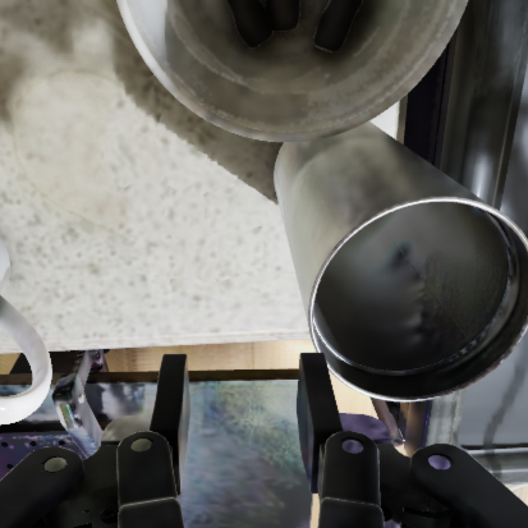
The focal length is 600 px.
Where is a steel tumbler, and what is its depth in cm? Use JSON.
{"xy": [459, 272], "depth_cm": 26.1}
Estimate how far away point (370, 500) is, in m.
0.121
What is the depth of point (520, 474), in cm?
42.2
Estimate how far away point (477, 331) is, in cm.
23.6
